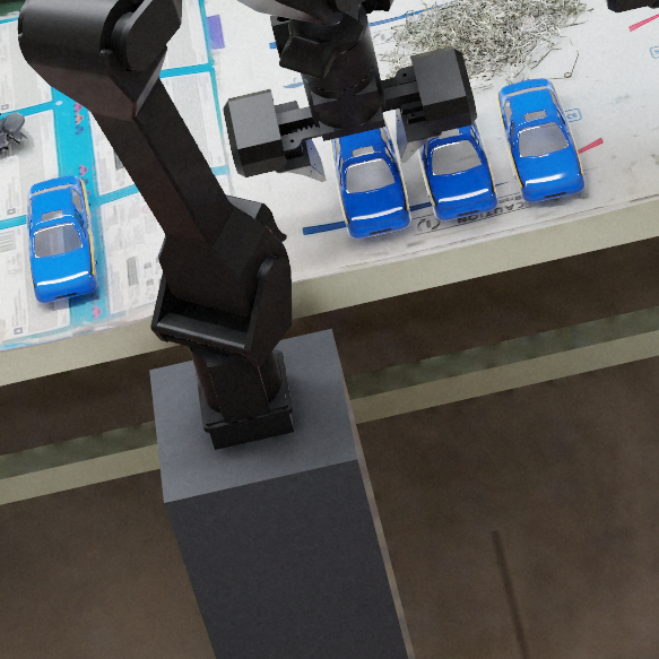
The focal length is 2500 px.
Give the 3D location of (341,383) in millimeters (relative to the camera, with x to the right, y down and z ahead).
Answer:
(9, 39, 1825)

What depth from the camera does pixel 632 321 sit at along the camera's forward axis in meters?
2.57

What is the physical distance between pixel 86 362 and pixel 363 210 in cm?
24.5

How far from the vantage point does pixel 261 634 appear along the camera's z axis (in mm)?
1875

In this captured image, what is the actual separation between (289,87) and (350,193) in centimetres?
19.0

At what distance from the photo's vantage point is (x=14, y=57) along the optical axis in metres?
2.20

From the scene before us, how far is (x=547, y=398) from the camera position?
2794mm

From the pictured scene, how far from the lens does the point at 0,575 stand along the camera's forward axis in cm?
275.2

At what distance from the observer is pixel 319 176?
1.94 metres

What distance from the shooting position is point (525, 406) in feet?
9.16

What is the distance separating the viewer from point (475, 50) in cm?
206.3

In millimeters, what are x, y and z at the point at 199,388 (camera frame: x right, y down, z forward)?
(-94, 42, 1813)

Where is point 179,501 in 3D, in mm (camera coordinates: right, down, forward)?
(-106, 121, 1771)

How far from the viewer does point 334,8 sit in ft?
5.67
